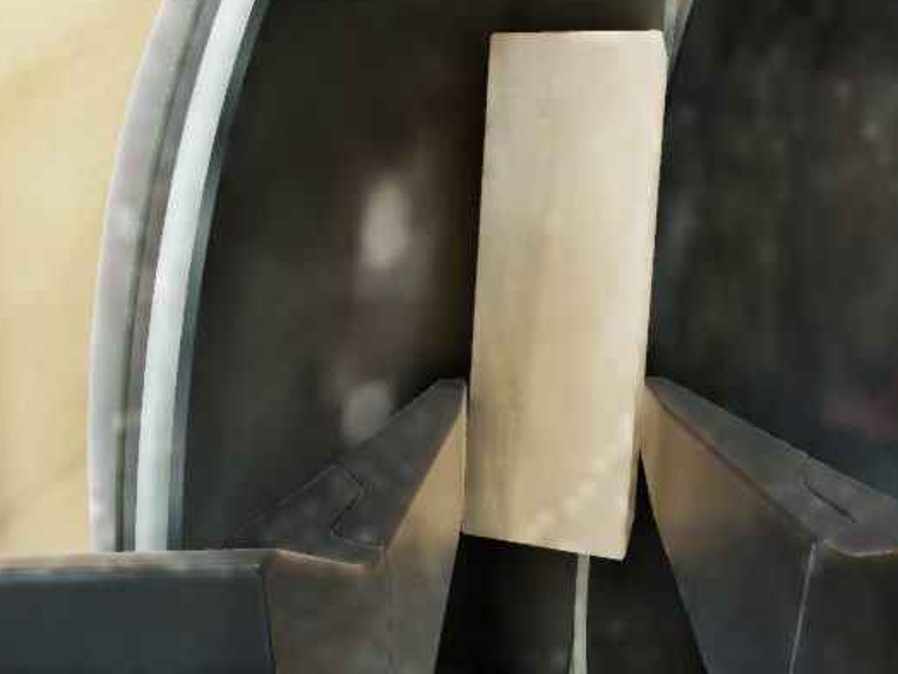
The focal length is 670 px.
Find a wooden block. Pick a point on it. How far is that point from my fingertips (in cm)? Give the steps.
Where the fingertips would meet: pixel (549, 409), depth ≈ 11.2 cm
Wooden block: pixel (547, 239), depth ≈ 9.6 cm
Ahead = object depth - fingertip depth = 9.6 - 11.2 = -1.6 cm
Right of the fingertips ≈ -0.1 cm
Down from the fingertips ≈ -2.8 cm
Straight-line distance = √(ahead² + right² + down²) = √((-1.6)² + (-0.1)² + (-2.8)²) = 3.2 cm
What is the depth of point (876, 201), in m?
0.111
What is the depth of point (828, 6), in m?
0.116
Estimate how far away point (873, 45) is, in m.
0.113
